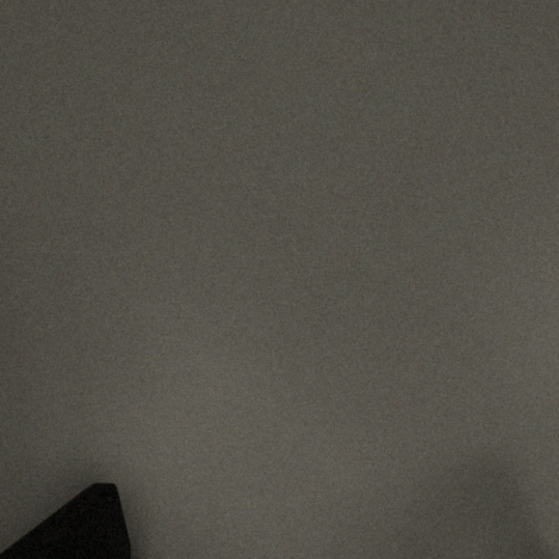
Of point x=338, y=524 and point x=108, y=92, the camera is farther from point x=108, y=92.
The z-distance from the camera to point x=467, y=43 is 17 cm.
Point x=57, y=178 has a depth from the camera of 16 cm.
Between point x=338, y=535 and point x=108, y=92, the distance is 9 cm.
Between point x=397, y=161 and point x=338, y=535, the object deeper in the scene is point x=397, y=161.
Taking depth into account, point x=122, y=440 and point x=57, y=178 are 5 cm apart.
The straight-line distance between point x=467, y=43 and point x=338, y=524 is 10 cm.
